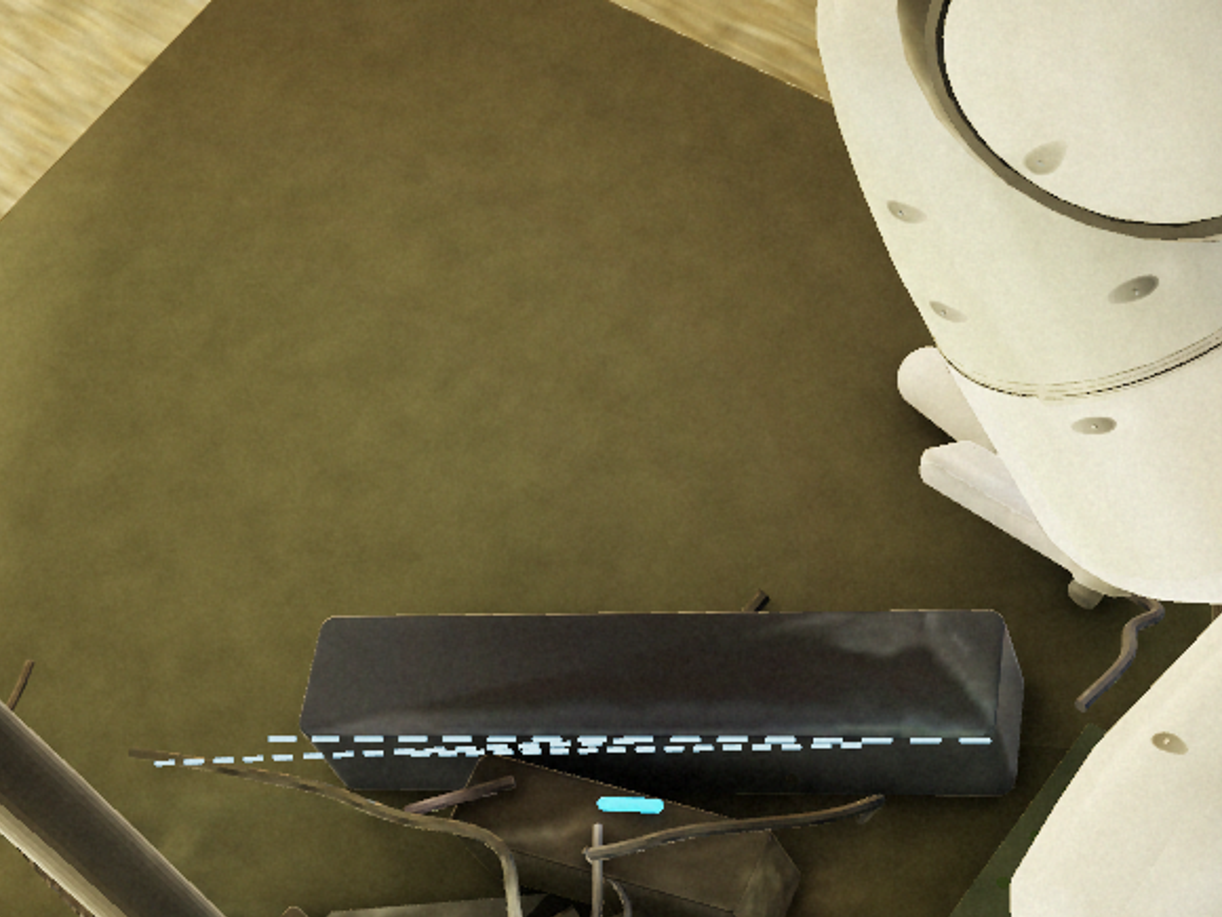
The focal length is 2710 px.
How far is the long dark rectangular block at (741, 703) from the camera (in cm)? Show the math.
Actual size ≈ 33.7 cm
Edges: (303, 703), (1021, 703)
Size in pixels = 1021 − 303 = 718 px
Distance = focal length × actual size ÷ size in pixels = 2710 × 33.7 ÷ 718 = 127.2 cm
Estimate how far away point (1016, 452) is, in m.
0.67
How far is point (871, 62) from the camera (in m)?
0.59
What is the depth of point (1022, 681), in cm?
124.5
